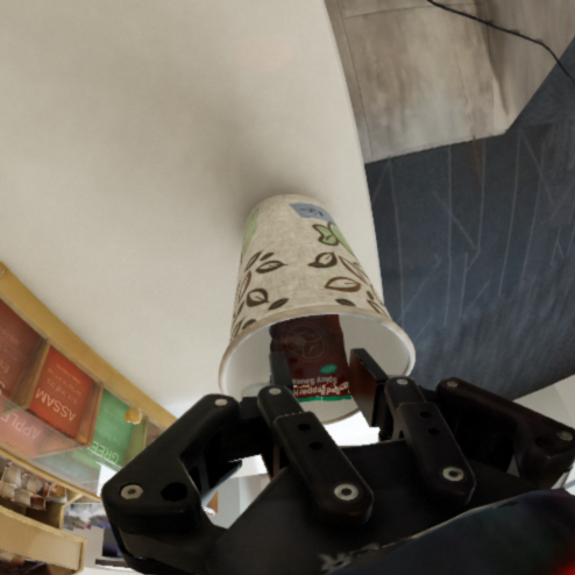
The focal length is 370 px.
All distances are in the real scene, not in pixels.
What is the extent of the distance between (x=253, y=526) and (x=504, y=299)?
1.951m

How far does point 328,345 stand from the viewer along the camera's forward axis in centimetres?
18.7

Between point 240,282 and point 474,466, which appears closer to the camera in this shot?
point 474,466

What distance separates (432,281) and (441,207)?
0.368m

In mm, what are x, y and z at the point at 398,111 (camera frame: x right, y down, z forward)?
(345, -539, 1011)

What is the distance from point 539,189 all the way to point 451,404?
1.550m

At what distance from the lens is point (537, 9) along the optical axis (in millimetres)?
759

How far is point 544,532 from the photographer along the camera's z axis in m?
0.030

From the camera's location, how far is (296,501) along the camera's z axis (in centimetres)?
7.3

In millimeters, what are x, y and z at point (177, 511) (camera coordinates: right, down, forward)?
(-23, 47, 66)

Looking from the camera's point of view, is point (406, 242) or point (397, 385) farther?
point (406, 242)

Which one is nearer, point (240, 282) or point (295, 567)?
point (295, 567)

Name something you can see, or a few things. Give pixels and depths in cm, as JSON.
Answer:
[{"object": "wooden tea box", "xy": [6, 391], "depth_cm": 19.0}]

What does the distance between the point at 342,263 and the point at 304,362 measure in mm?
51

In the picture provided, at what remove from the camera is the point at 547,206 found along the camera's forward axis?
1.296 metres

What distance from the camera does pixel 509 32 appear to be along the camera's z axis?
816mm

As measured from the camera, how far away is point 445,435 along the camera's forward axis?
0.085m

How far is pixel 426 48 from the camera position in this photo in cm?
87.6
